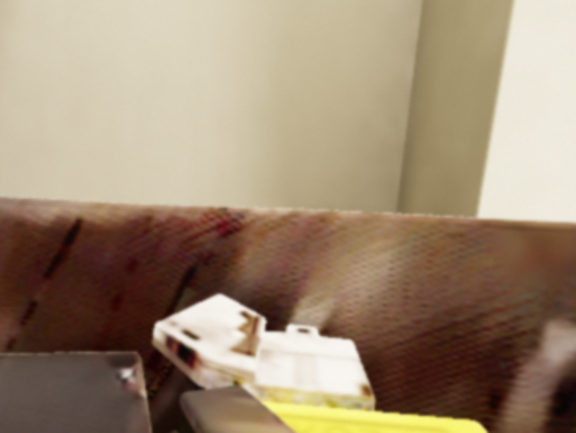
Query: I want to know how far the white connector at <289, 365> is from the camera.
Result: That's 0.074 m.
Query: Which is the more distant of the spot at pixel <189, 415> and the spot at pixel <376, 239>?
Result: It's the spot at pixel <376, 239>.
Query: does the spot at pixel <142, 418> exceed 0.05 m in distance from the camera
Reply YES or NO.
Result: YES
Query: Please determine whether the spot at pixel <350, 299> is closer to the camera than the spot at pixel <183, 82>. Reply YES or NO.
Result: YES
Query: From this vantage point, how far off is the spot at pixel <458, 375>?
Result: Around 0.091 m.
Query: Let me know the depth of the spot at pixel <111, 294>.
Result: Close to 0.098 m.
